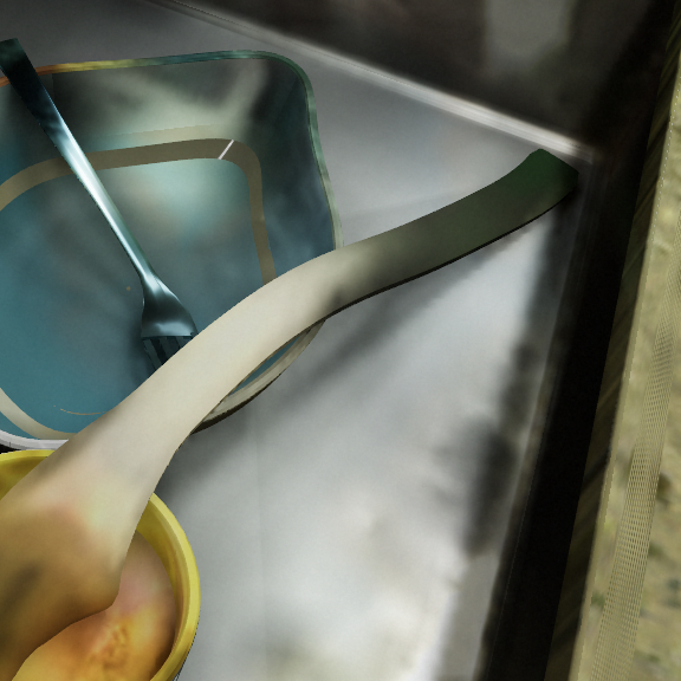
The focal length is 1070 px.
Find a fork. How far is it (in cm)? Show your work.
Pixel: (166, 324)
Opposite edges: (14, 37), (171, 339)
Apparent size = √((171 − 14)² + (339 − 37)²) = 340 px
Real size ≈ 14.8 cm
Distance from the camera = focal length × real size ÷ apparent size = 1070 × 14.8 ÷ 340 = 46.6 cm
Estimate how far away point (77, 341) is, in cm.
44.3
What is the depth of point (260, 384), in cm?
38.0
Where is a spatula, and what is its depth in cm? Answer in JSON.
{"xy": [89, 530], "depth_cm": 31.0}
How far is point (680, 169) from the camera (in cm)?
36.3
